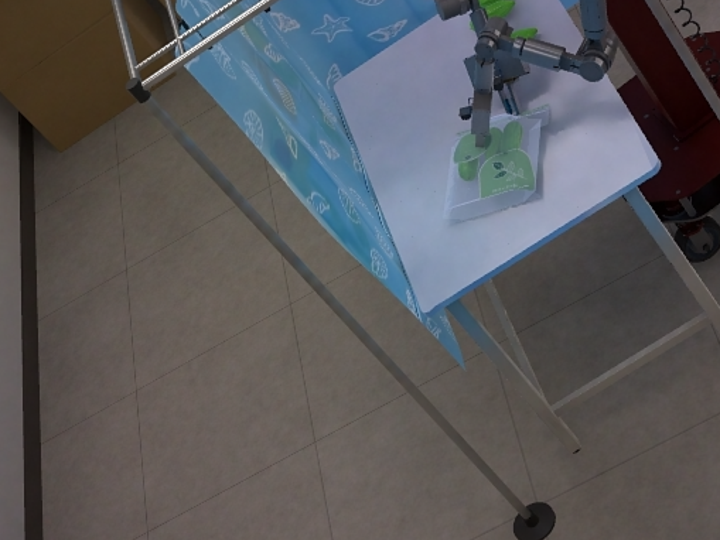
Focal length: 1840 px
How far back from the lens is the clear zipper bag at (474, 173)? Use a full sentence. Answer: The picture puts the clear zipper bag at (474, 173) at a depth of 4.47 meters.
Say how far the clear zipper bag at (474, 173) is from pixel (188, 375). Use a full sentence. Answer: The actual distance between the clear zipper bag at (474, 173) and pixel (188, 375) is close to 1.74 meters.
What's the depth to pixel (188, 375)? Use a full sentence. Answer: The z-distance from the camera to pixel (188, 375) is 5.88 meters.
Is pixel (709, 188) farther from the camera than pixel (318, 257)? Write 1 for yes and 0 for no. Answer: 0
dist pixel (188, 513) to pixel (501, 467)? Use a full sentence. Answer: The actual distance between pixel (188, 513) and pixel (501, 467) is close to 1.06 meters.
